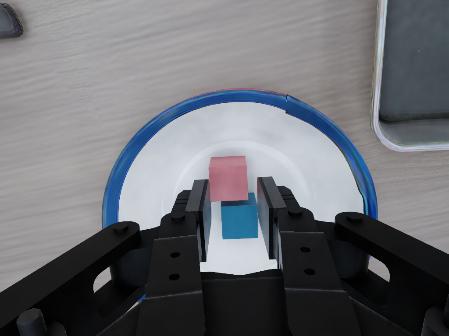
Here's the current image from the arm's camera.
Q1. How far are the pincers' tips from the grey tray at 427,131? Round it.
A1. About 12 cm from the grey tray at 427,131.

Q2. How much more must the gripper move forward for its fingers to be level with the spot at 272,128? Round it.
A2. Estimated 4 cm.

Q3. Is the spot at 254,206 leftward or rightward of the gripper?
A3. I'm going with right.

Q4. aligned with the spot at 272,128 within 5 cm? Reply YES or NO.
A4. YES

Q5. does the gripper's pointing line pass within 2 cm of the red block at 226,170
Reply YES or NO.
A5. YES

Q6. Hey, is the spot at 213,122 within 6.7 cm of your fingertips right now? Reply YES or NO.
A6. YES

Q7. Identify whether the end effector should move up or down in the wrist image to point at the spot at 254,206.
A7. Down.

